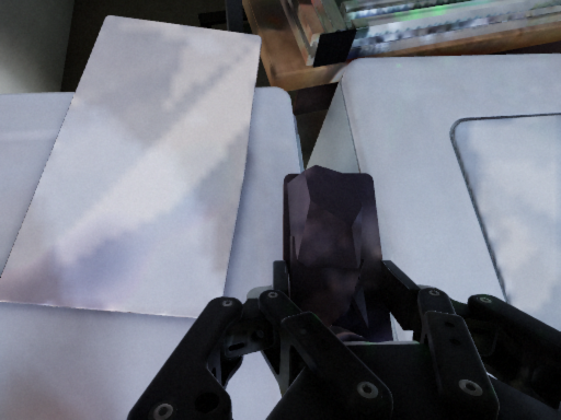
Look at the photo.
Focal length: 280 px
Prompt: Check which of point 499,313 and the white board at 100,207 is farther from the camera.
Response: The white board at 100,207.

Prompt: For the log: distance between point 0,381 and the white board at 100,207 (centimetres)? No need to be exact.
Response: Looks like 13cm.

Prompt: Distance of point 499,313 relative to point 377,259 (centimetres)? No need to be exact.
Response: About 6cm apart.

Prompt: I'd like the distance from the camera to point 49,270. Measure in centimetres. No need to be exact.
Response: Maybe 20cm.

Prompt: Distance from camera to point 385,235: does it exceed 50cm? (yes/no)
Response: No

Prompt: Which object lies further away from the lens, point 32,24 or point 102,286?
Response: Point 32,24, by depth.

